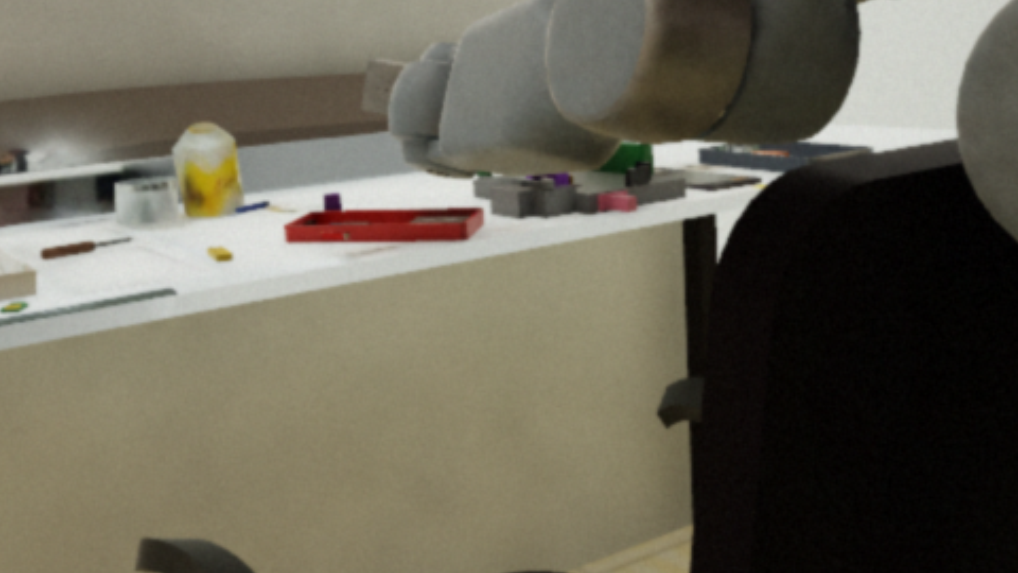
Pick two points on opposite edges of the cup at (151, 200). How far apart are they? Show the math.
Real size: about 6.6 cm
Edges: (115, 200), (178, 200)
Size in the image = 178 - 115 = 63 px
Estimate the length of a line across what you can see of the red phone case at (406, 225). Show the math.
Real size: about 18.2 cm
Edges: (284, 227), (483, 224)
Size in the image = sqrt((483 - 284)^2 + (227 - 224)^2) = 199 px
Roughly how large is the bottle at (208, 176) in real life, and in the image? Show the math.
Real size: about 9.2 cm
Edges: (201, 133), (215, 216)
Size in the image = sqrt((215 - 201)^2 + (216 - 133)^2) = 84 px
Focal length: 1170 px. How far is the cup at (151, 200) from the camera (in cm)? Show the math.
Depth = focal length * real size / size in the image = 1170 * 6.6 / 63 = 122.6 cm
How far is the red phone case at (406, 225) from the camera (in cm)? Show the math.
Depth = focal length * real size / size in the image = 1170 * 18.2 / 199 = 107.0 cm
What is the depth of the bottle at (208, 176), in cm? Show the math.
Depth = focal length * real size / size in the image = 1170 * 9.2 / 84 = 128.1 cm
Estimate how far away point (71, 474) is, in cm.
146.8
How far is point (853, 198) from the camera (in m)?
0.59
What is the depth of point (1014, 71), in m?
0.53
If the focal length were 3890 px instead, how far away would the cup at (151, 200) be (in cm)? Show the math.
Depth = focal length * real size / size in the image = 3890 * 6.6 / 63 = 407.5 cm
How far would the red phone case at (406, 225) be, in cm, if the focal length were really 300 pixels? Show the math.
Depth = focal length * real size / size in the image = 300 * 18.2 / 199 = 27.4 cm
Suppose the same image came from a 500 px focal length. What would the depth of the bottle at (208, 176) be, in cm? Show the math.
Depth = focal length * real size / size in the image = 500 * 9.2 / 84 = 54.8 cm
